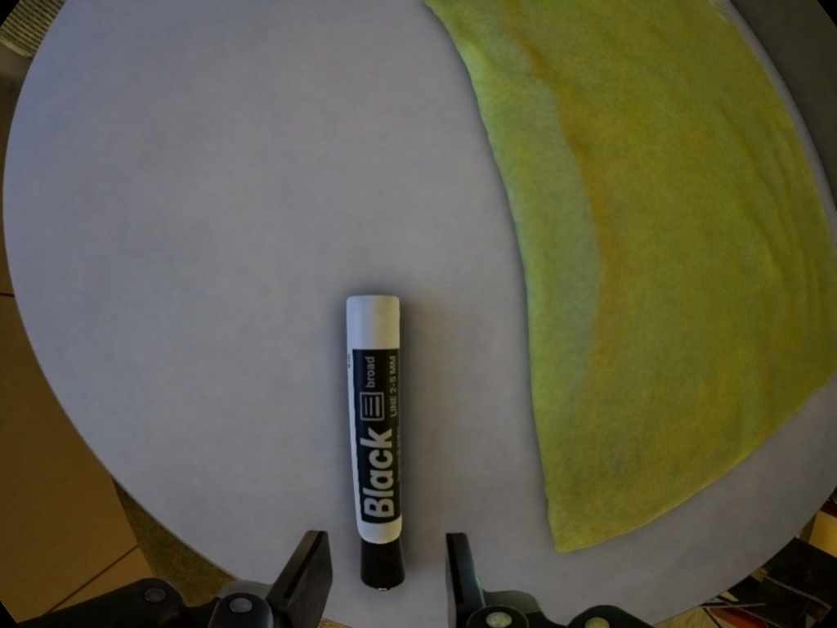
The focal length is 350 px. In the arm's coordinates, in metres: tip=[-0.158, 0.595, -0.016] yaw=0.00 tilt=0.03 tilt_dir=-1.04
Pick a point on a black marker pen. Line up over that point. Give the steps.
Black marker pen: pixel (384, 441)
Spot straight below the gripper: (391, 522)
Gap right in the picture ≈ -0.001 m
Gap up in the picture ≈ 0.033 m
Picture right, in the arm's axes = (cos(yaw), sin(yaw)) = (cos(0.00), sin(0.00)) = (1.000, 0.000)
Picture up, in the arm's axes = (-sin(yaw), cos(yaw)) = (0.000, 1.000)
Move = gap right · picture right + gap up · picture up = -0.001 · (1.000, 0.000) + 0.033 · (0.000, 1.000) = (-0.001, 0.033) m
New position = tip + move = (-0.158, 0.595) + (-0.001, 0.033) = (-0.159, 0.628) m
Length of the move = √((-0.001)² + 0.033²) = 0.033 m
Lined up before moving (within 0.02 m)? 0.033 ≥ 0.02, so no
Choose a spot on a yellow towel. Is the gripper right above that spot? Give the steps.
Yellow towel: pixel (680, 233)
Spot straight below the gripper: (391, 522)
Gap right in the picture ≈ 0.129 m
Gap up in the picture ≈ 0.114 m
Picture right, in the arm's axes = (cos(yaw), sin(yaw)) = (cos(0.00), sin(0.00)) = (1.000, 0.000)
Picture up, in the arm's axes = (-sin(yaw), cos(yaw)) = (0.000, 1.000)
Move = gap right · picture right + gap up · picture up = 0.129 · (1.000, 0.000) + 0.114 · (0.000, 1.000) = (0.129, 0.114) m
New position = tip + move = (-0.158, 0.595) + (0.129, 0.114) = (-0.029, 0.709) m
Length of the move = √(0.129² + 0.114²) = 0.172 m
Lined up (within 0.02 m)? 0.172 ≥ 0.02, so no
